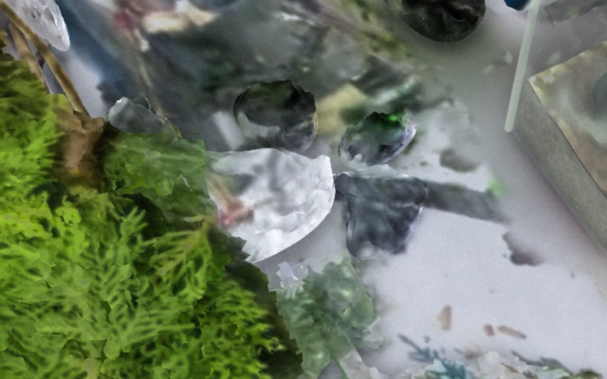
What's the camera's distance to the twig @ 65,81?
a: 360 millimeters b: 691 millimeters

b: 691 millimeters

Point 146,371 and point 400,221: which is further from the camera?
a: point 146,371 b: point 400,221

b: point 400,221

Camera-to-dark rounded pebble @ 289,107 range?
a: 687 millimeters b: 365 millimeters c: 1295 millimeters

a: 687 millimeters

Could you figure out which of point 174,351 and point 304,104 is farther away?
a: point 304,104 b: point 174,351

a: point 304,104

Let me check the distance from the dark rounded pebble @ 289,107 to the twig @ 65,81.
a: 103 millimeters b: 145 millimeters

a: 103 millimeters

